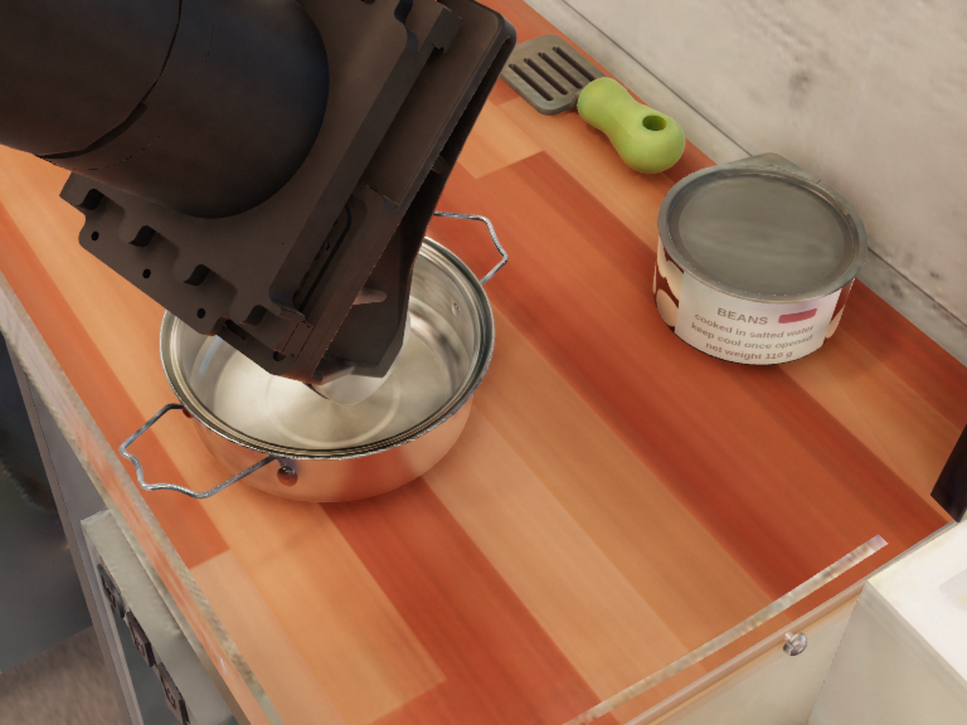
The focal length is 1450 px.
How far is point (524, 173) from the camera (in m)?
0.52
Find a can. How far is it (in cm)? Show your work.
Pixel: (676, 291)
Edge pixels: (653, 290), (834, 329)
Apparent size = sqrt((834 - 653)^2 + (329 - 290)^2) = 185 px
Physical size: about 5.7 cm
Distance from the camera = focal length * physical size / apparent size = 1450 * 5.7 / 185 = 44.7 cm
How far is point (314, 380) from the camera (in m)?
0.36
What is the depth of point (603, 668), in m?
0.38
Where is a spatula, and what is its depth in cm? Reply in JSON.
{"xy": [644, 139], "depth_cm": 50.3}
